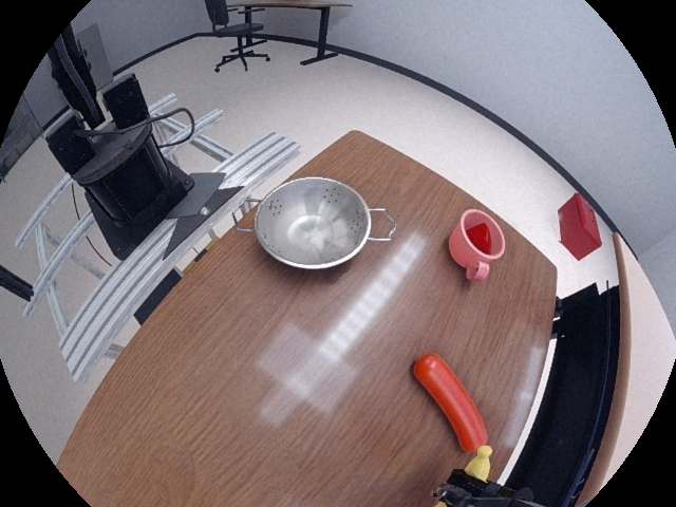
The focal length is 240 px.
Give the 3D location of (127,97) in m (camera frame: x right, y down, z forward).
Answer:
(-0.180, -0.133, 0.121)

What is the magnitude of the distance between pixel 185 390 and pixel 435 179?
38.1cm

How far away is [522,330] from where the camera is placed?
22.0 centimetres

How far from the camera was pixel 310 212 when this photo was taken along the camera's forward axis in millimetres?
248

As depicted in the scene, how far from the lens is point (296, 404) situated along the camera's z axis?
17.0cm

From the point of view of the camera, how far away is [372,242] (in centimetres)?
24.9

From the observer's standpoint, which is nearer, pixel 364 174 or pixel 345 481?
pixel 345 481

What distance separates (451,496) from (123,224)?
338mm

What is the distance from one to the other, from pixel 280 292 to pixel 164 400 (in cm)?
15.4

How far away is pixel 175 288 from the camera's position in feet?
0.654

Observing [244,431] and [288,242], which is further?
[288,242]

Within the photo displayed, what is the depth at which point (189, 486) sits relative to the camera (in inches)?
4.48

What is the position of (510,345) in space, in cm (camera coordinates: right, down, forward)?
(19.2, 10.3, 21.0)

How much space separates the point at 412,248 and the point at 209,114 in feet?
1.290

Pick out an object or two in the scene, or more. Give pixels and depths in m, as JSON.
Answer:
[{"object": "silver metal colander", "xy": [331, 208], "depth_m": 0.249}, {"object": "pink cup", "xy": [473, 260], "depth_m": 0.223}, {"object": "red sausage", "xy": [472, 427], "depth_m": 0.149}, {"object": "yellow banana", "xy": [483, 469], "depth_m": 0.098}]

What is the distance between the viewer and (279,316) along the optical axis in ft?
0.666

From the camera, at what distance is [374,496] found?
0.133 m

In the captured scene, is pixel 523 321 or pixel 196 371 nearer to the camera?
pixel 196 371
